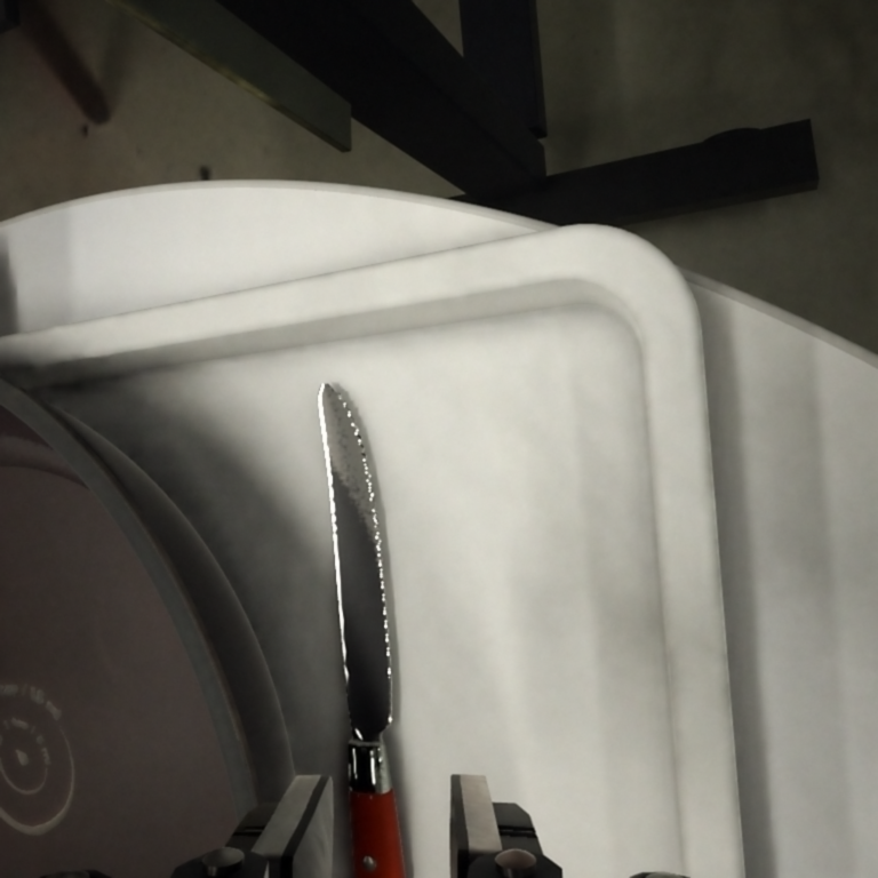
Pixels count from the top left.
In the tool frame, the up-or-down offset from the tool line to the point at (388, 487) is 2.7 inches up.
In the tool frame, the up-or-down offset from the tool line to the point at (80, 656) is 0.3 inches up.
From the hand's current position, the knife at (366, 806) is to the left.
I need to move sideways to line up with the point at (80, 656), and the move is 4.9 inches to the left.
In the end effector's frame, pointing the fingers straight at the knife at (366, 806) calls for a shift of 0.5 inches to the left and 1.1 inches down.
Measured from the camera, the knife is 8.9 inches away.
